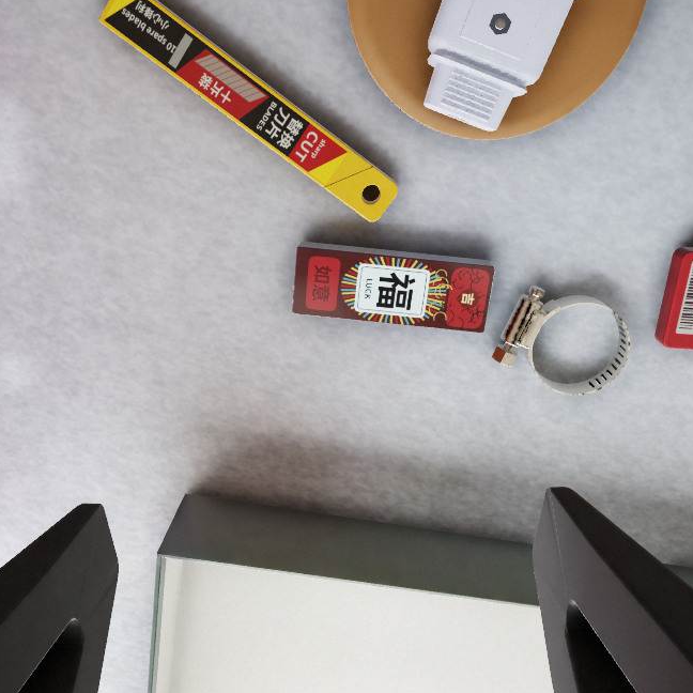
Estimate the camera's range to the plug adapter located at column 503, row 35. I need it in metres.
0.184 m

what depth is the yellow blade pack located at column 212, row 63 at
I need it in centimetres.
21.8 cm

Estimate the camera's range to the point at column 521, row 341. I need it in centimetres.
24.1 cm

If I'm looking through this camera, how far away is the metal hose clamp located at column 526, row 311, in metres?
0.239 m

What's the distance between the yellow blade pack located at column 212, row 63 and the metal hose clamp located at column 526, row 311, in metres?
0.129 m

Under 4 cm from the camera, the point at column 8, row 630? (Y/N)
N

